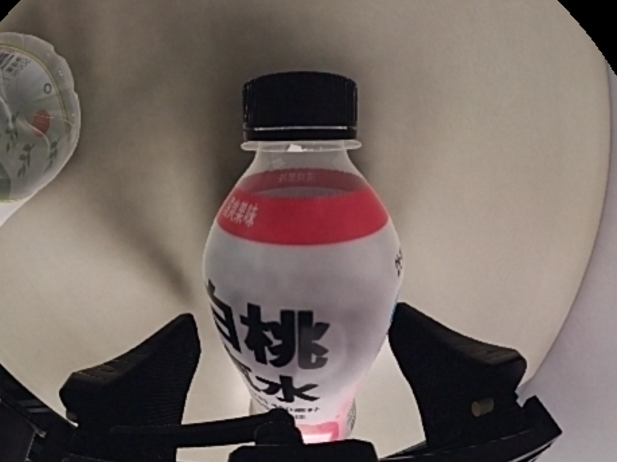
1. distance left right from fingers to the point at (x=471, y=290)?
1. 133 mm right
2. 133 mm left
1
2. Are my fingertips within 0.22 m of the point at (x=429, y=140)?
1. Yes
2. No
1
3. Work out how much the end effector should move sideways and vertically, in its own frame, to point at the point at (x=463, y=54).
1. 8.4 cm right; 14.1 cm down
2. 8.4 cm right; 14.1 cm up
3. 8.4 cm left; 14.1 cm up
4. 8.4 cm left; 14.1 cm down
2
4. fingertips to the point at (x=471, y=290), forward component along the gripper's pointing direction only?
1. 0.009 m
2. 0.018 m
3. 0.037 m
3
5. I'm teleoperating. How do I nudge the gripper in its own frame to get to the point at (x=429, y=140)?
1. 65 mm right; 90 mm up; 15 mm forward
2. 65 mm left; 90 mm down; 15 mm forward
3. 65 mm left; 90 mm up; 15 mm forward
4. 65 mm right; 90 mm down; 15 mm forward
1
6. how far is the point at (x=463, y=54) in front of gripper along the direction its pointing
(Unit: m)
0.009 m.
